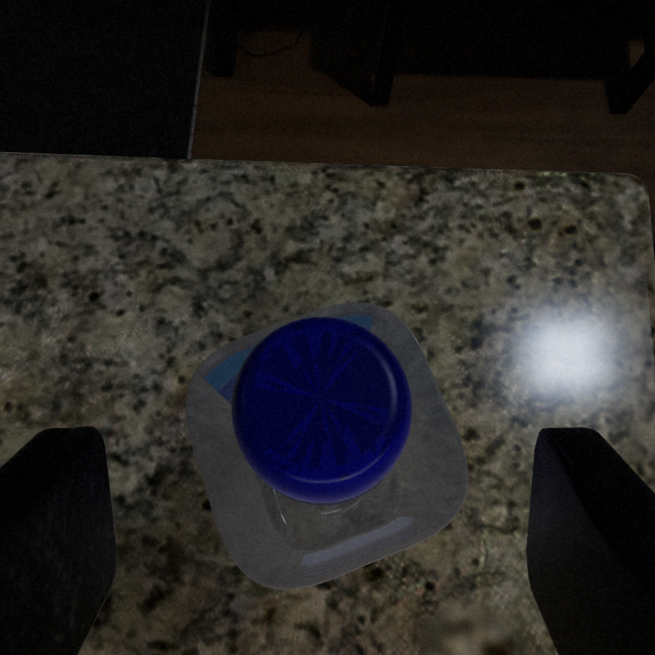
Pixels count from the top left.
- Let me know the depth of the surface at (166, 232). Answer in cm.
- Its depth is about 29.9 cm.
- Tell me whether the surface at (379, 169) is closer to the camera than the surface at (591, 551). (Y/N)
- N
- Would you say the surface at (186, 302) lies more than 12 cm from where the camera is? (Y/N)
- Y
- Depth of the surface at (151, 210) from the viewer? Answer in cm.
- Looks like 30.3 cm.
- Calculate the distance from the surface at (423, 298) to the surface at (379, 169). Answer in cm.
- I get 7.4 cm.
